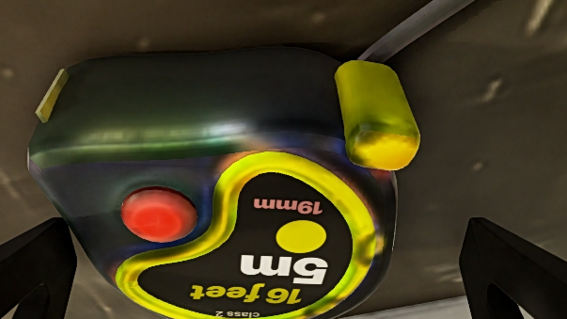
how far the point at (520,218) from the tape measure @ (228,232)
0.100 metres
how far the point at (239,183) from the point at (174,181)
0.012 metres
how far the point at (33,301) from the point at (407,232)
0.108 metres
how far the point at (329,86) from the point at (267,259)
0.040 metres
